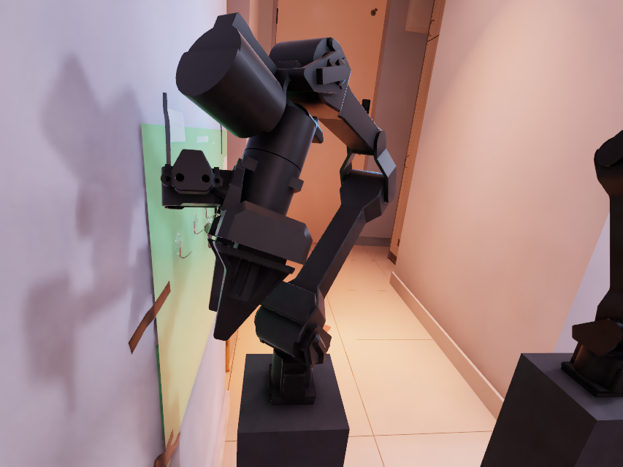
Question: What is the distance between the camera and the spot at (x=376, y=139) (mm)?
Answer: 439 millimeters

Question: How far back from the lens is the spot at (x=608, y=451) (mm)?
Answer: 469 millimeters

Question: what is distance of the spot at (x=215, y=306) to the camera
Answer in mm.
Answer: 316 millimeters

Question: Is the gap between the camera and the spot at (x=526, y=387) smaller than 300 millimeters?
Answer: no

Question: How far is the spot at (x=616, y=454) from where the picture was taken (mm)?
Answer: 474 millimeters

Question: The spot at (x=55, y=287) — depth (mm)?
Answer: 195 millimeters

Question: For the log: distance between the spot at (x=215, y=306) and the spot at (x=376, y=139) (mm)?
Answer: 310 millimeters

Question: Give the 3D distance separating the spot at (x=55, y=287) and the spot at (x=608, y=451). Answer in mm.
Answer: 728 millimeters

